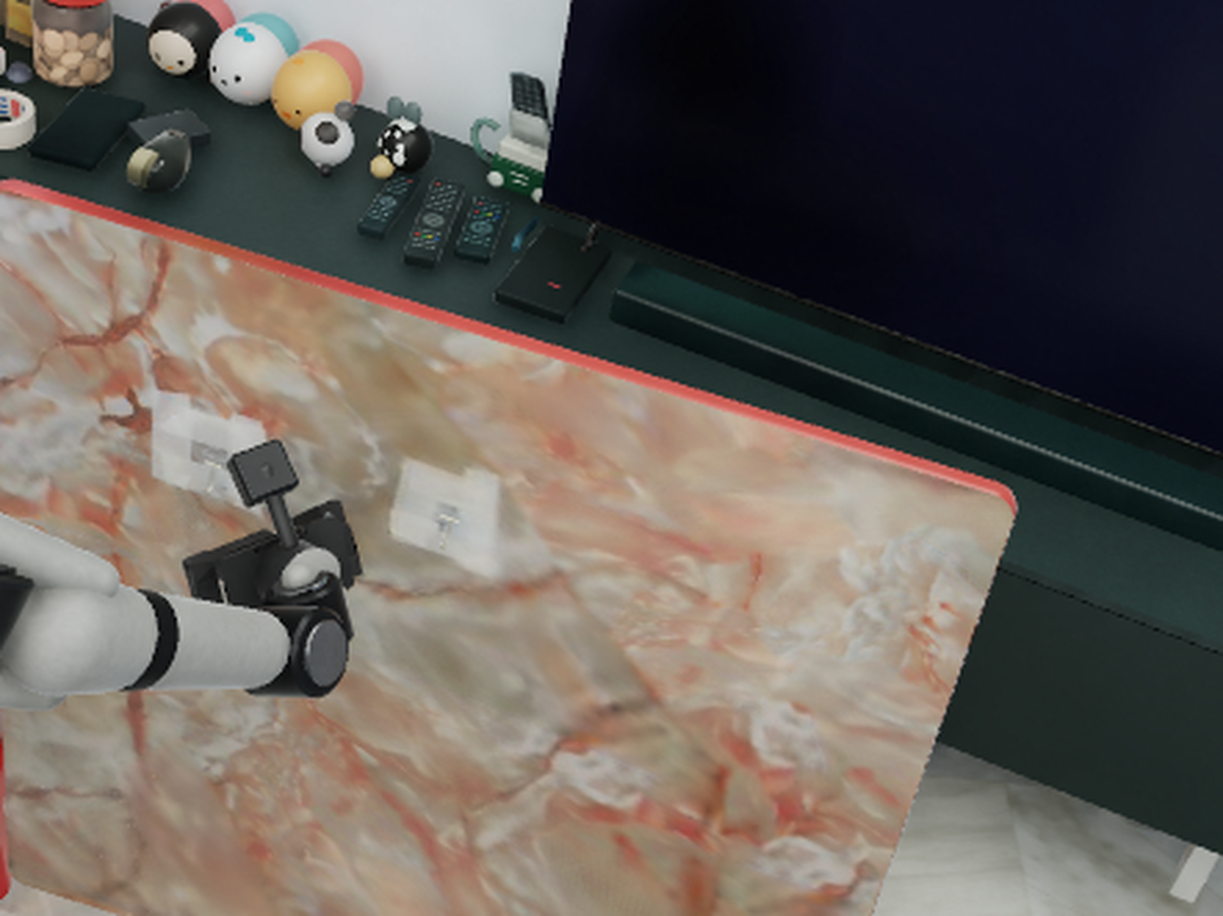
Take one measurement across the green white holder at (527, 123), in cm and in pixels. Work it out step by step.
Physical span ≈ 17.1 cm
Edge pixels: (502, 187), (519, 72)
Apparent span = √((519 - 502)² + (187 - 72)²) = 116 px
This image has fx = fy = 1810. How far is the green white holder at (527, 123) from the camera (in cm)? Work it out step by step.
Distance from the camera = focal length × physical span / apparent span = 1810 × 17.1 / 116 = 266.8 cm
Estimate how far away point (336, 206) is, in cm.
250.9
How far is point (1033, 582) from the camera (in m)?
2.239
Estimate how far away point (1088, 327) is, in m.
2.383
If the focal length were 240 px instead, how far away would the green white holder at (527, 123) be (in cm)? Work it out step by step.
Distance from the camera = focal length × physical span / apparent span = 240 × 17.1 / 116 = 35.4 cm
